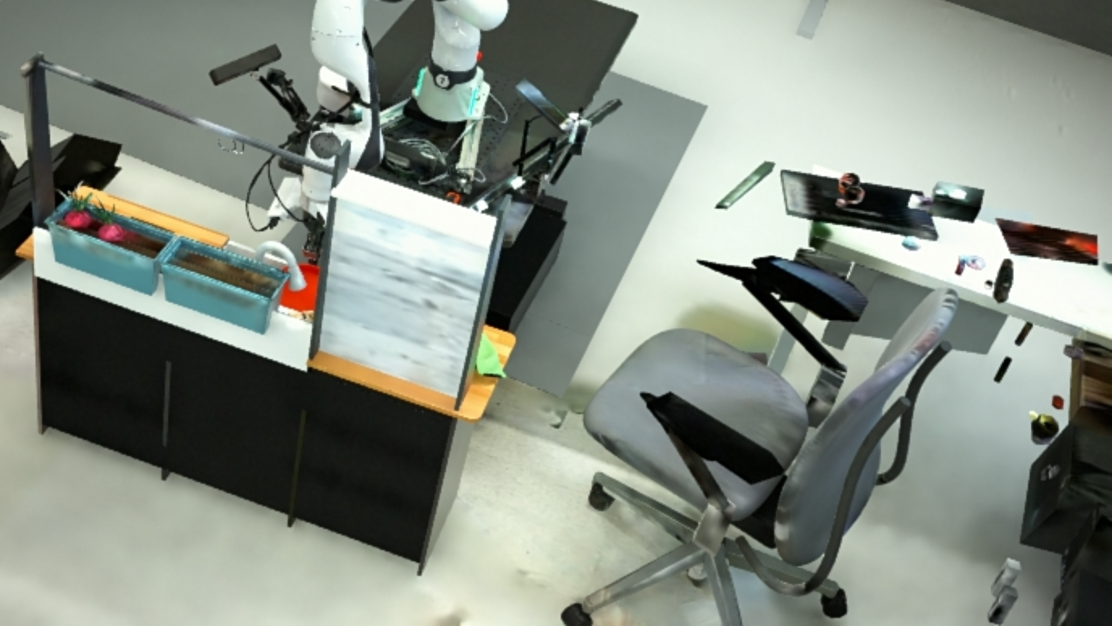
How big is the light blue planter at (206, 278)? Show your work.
Physical size ~ 26.9 cm
Opposite edges: (158, 262), (279, 304)
Size in the image = sqrt((279 - 158)**2 + (304 - 262)**2) = 128 px
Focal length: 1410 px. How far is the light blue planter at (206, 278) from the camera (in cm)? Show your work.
Distance = focal length * physical size / size in the image = 1410 * 26.9 / 128 = 296.3 cm
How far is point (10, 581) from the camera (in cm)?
319.2
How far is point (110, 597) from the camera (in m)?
3.205
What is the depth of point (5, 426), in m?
3.526
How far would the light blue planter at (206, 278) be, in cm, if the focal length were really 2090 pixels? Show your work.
Distance = focal length * physical size / size in the image = 2090 * 26.9 / 128 = 439.2 cm
